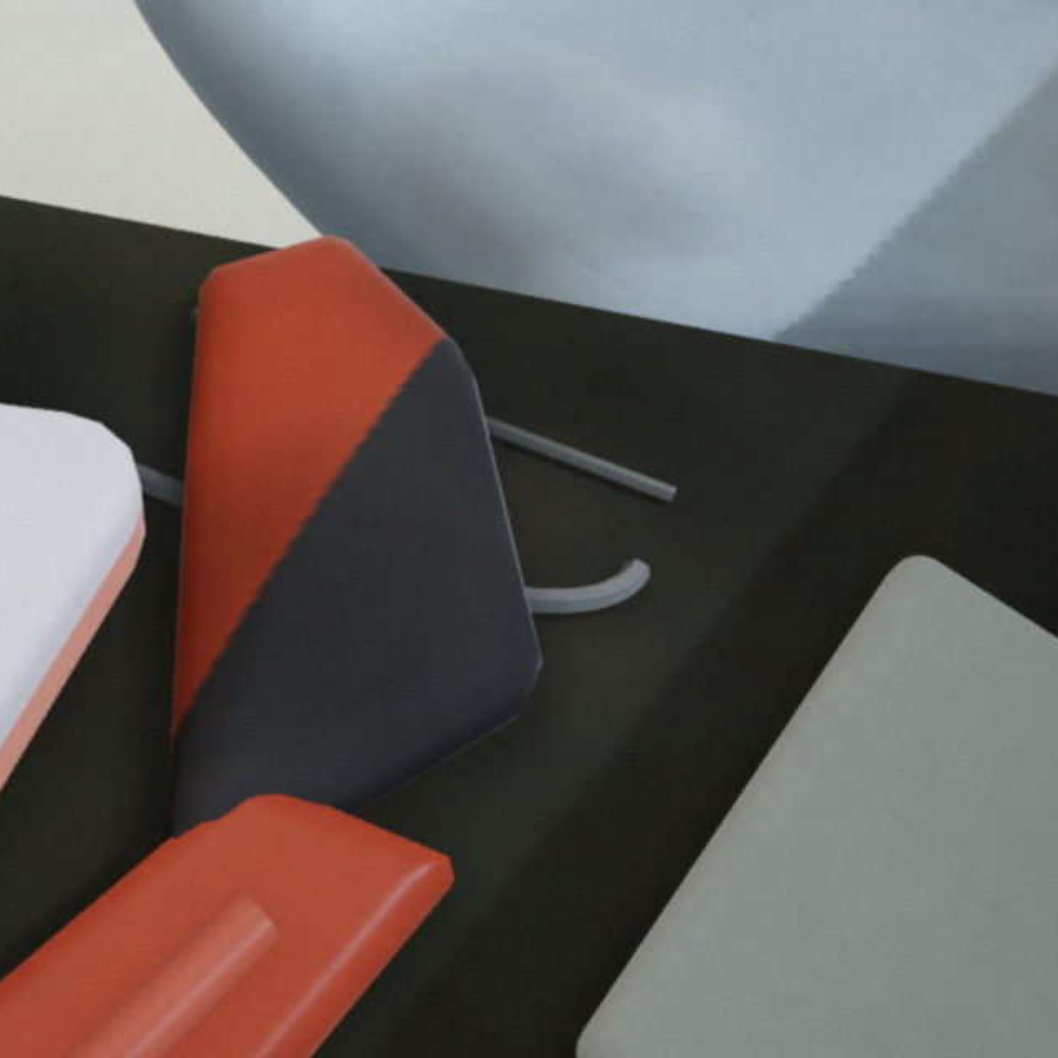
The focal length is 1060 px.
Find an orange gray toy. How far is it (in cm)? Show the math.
Location: (349, 470)
Edge pixels: (182, 534), (515, 551)
Size in pixels = √((515 - 182)² + (551 - 534)²) = 333 px
Real size ≈ 3.4 cm
Distance from the camera = focal length · real size / size in pixels = 1060 · 3.4 / 333 = 10.8 cm
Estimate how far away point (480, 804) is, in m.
0.10
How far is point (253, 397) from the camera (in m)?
0.11
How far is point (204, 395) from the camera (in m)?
0.12
